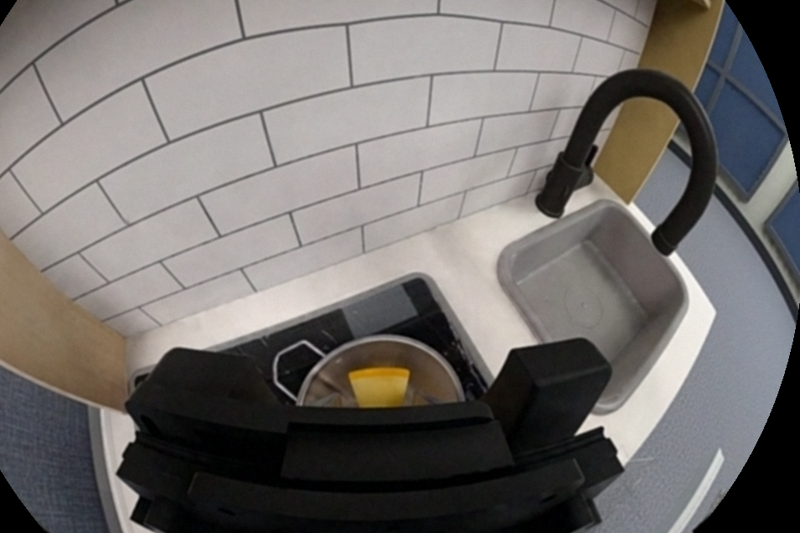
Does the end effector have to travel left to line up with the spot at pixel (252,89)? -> Yes.
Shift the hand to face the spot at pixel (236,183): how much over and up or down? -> 80 mm to the left, 105 mm up.
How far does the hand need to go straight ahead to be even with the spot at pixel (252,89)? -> 33 mm.
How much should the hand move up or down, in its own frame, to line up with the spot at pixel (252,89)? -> 154 mm up.
